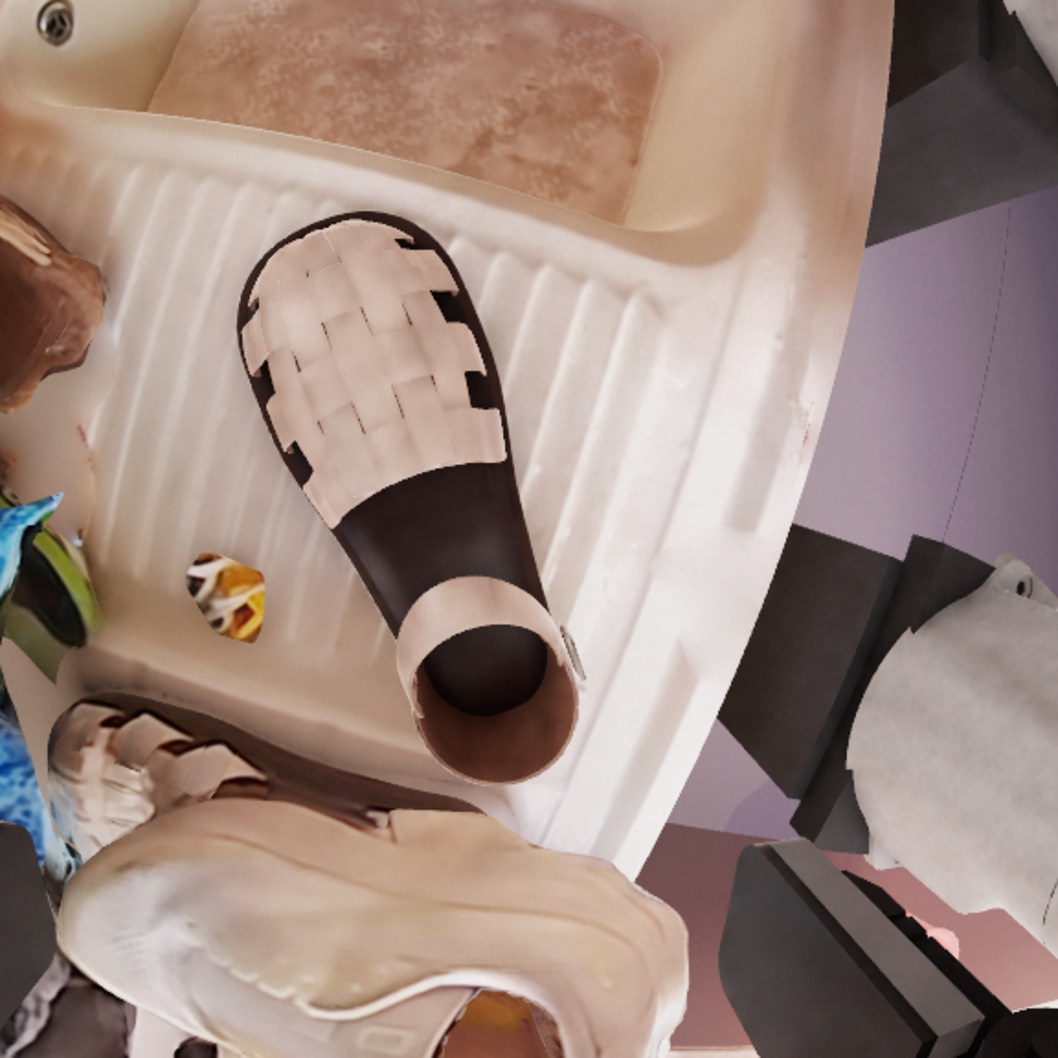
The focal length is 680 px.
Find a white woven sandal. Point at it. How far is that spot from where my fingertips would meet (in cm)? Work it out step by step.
Where the fingertips would meet: pixel (374, 901), depth ≈ 7.3 cm
White woven sandal: pixel (333, 393), depth ≈ 23.1 cm
Forward = object depth − fingertip depth = 23.1 − 7.3 = 15.8 cm
Right of the fingertips ≈ -3.0 cm
Down from the fingertips ≈ -9.2 cm
Distance = √(forward² + right² + down²) = √(15.8² + (-3.0)² + (-9.2)²) = 18.5 cm
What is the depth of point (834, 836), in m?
0.290
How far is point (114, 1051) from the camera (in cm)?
25.5
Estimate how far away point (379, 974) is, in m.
0.159
